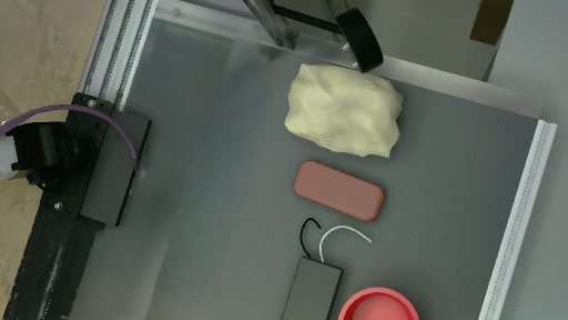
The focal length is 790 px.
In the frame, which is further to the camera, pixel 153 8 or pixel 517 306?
pixel 153 8

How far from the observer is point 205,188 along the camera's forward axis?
1261mm

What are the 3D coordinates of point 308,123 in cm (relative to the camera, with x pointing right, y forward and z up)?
(3.7, 116.7, 5.3)

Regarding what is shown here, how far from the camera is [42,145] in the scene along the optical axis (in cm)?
115.8

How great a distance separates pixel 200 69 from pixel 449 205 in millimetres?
451

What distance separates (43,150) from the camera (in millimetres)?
1157

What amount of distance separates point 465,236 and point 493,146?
5.60 inches

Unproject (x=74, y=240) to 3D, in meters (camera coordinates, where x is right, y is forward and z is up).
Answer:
(-0.343, 1.291, -0.132)

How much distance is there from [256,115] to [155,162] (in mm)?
183

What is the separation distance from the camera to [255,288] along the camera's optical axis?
1.234 metres

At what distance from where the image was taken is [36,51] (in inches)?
52.58

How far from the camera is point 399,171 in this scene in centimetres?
121.2

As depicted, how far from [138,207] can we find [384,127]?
423 mm

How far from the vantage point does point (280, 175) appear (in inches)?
48.93

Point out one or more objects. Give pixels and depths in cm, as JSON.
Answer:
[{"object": "dark grey box", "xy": [305, 287], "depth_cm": 119.7}, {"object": "reddish rounded block", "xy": [311, 175], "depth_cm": 121.8}]

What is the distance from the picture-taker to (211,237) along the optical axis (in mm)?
1253

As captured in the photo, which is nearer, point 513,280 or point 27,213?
point 513,280
